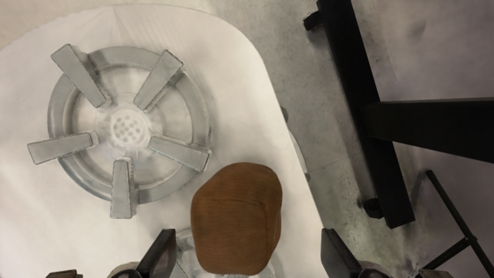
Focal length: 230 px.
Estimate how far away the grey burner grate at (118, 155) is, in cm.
18.2
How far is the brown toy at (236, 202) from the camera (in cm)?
15.1
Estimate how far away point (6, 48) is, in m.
0.19
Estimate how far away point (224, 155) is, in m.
0.20
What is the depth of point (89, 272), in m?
0.22
